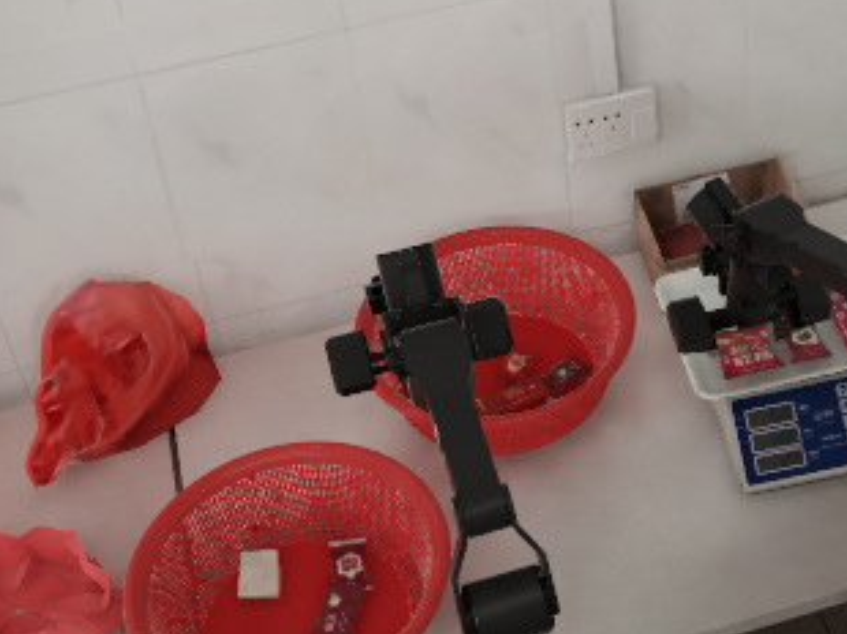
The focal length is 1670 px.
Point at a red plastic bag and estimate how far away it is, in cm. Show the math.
Pixel: (148, 342)
Endpoints: (70, 292), (136, 447)
Span in the image = √((136 - 70)² + (447 - 292)²) = 168 px
Actual span ≈ 21.1 cm
Depth = focal length × actual span / span in the image = 1670 × 21.1 / 168 = 209.7 cm
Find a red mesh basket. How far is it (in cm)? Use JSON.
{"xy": [173, 621], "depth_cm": 181.8}
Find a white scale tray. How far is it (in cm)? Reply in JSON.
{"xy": [706, 381], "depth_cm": 198.8}
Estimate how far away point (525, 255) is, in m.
2.17
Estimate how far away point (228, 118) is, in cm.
198.8
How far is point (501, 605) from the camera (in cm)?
138.9
